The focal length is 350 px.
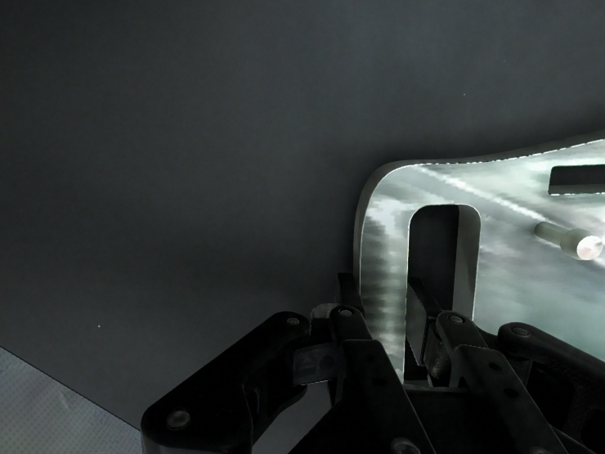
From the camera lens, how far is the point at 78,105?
16.1 centimetres

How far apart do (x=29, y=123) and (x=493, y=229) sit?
0.211m

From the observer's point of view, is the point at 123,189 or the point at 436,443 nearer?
the point at 436,443

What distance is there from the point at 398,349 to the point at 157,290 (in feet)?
0.404

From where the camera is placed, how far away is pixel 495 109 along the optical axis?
0.508ft

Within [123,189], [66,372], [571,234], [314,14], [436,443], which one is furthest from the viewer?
[66,372]

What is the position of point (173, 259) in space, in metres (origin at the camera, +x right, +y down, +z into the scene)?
(-0.065, 0.017, 0.179)

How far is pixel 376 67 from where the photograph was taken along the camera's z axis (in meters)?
0.152

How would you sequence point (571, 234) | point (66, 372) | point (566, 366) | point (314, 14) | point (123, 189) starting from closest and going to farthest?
point (566, 366) → point (571, 234) → point (314, 14) → point (123, 189) → point (66, 372)

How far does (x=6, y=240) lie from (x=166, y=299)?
8.6 centimetres

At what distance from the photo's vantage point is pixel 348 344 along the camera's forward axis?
0.096m

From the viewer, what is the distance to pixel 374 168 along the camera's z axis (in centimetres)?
16.3

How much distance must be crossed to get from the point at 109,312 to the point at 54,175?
7.5 cm

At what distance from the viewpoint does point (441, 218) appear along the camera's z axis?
168 mm

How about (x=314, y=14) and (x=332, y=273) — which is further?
(x=332, y=273)

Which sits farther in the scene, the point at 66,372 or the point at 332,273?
the point at 66,372

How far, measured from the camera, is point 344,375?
0.095 m

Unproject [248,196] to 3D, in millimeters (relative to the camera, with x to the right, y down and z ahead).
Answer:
(-26, -14, 169)

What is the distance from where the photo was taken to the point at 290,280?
180mm

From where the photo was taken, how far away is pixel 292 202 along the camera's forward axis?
169 mm

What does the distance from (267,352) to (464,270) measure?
10.2 centimetres

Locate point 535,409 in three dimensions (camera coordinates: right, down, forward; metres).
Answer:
(0.051, 0.040, 0.077)

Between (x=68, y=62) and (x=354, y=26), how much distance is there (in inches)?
4.98
